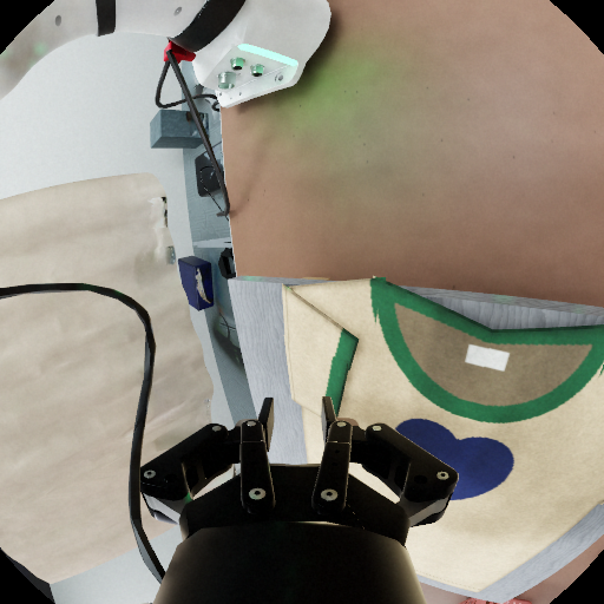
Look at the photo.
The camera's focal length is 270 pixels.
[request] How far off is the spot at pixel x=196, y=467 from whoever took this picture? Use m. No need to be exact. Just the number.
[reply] 0.11
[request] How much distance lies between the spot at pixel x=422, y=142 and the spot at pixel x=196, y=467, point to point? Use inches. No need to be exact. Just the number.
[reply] 12
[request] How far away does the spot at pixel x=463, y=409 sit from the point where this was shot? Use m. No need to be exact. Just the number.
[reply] 0.14
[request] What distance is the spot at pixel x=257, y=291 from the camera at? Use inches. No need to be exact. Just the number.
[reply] 10
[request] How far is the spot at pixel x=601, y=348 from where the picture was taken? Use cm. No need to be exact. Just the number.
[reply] 8
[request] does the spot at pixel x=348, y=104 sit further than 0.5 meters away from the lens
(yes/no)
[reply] No
